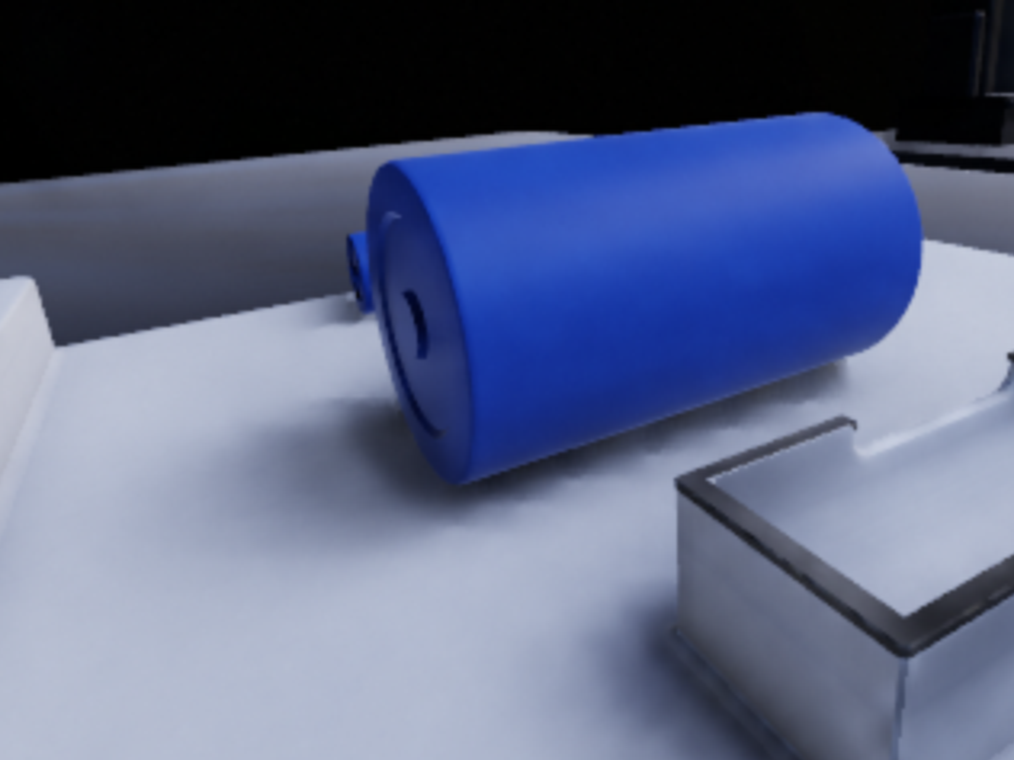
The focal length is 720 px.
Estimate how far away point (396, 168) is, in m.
0.067
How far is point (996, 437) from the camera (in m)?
0.065
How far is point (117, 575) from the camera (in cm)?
6.4
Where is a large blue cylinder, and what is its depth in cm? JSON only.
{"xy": [556, 290], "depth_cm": 6.2}
